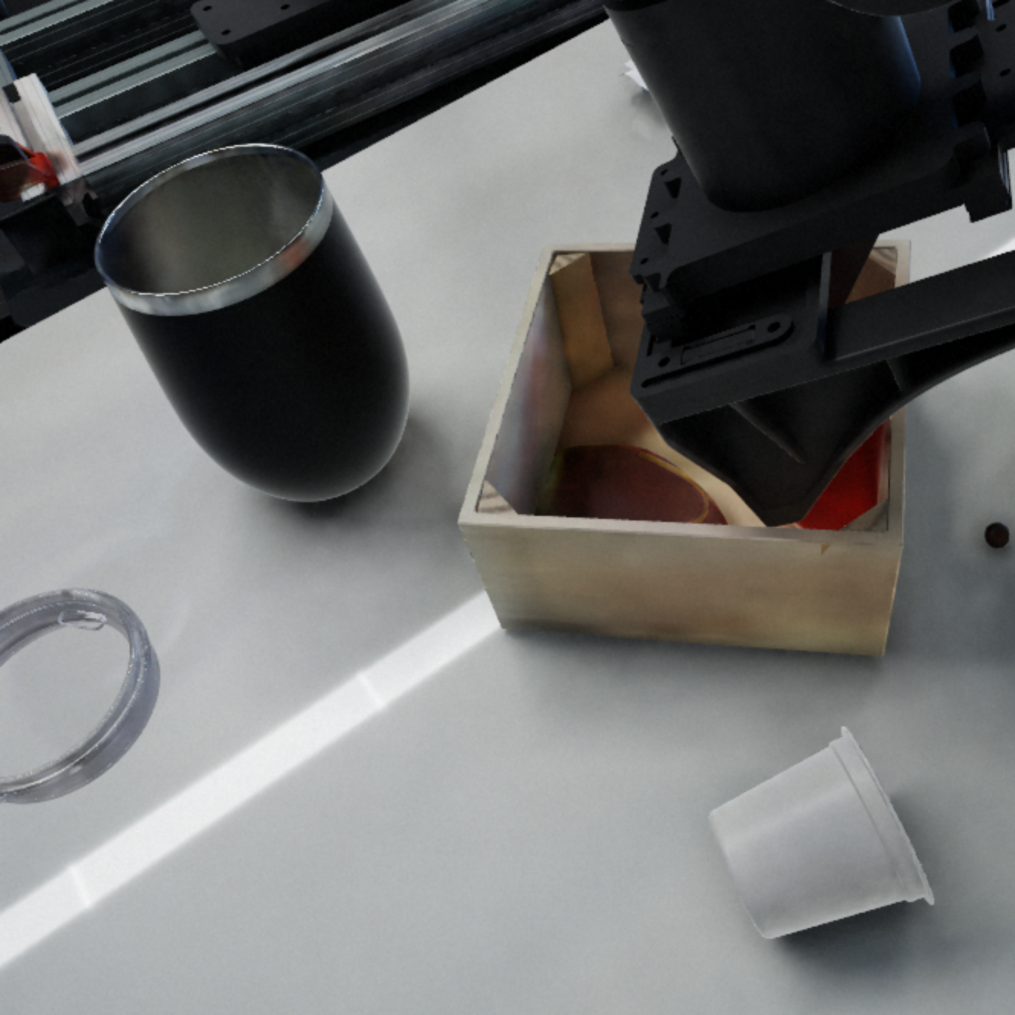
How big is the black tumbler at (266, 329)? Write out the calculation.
Actual size ≈ 12.8 cm
Opposite edges: (178, 163), (351, 489)
Size in pixels = √((351 - 178)² + (489 - 163)²) = 369 px
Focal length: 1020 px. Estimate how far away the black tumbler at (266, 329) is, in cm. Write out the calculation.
Distance from the camera = focal length × actual size / size in pixels = 1020 × 12.8 / 369 = 35.4 cm
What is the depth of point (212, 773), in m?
0.348
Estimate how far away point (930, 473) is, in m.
0.373
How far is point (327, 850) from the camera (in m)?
0.326
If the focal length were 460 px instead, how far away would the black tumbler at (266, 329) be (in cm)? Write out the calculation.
Distance from the camera = focal length × actual size / size in pixels = 460 × 12.8 / 369 = 16.0 cm
